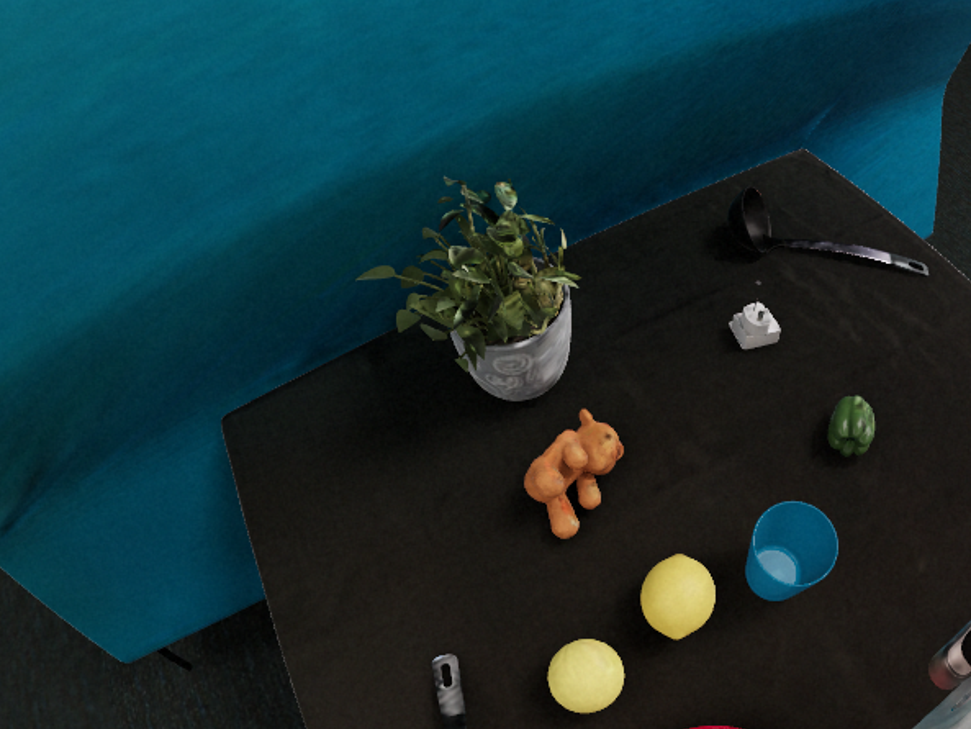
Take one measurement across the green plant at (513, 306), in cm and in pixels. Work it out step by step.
Physical size ≈ 19.6 cm
Opposite edges: (422, 227), (568, 354)
Size in the image = √((568 - 422)² + (354 - 227)²) = 194 px
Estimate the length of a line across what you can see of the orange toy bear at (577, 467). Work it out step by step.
Physical size ≈ 10.2 cm
Opposite edges: (547, 506), (610, 426)
Size in the image = √((610 - 547)² + (506 - 426)²) = 102 px
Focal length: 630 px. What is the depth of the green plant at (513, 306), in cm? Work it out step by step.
Depth = focal length · physical size / size in the image = 630 · 19.6 / 194 = 63.6 cm
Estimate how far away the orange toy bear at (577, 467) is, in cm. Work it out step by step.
Depth = focal length · physical size / size in the image = 630 · 10.2 / 102 = 63.0 cm
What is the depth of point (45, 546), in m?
0.767
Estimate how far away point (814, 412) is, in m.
0.628
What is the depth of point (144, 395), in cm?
66.3
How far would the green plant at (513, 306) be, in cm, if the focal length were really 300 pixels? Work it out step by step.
Depth = focal length · physical size / size in the image = 300 · 19.6 / 194 = 30.3 cm
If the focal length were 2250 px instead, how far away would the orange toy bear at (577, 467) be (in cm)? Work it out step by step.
Depth = focal length · physical size / size in the image = 2250 · 10.2 / 102 = 225.0 cm
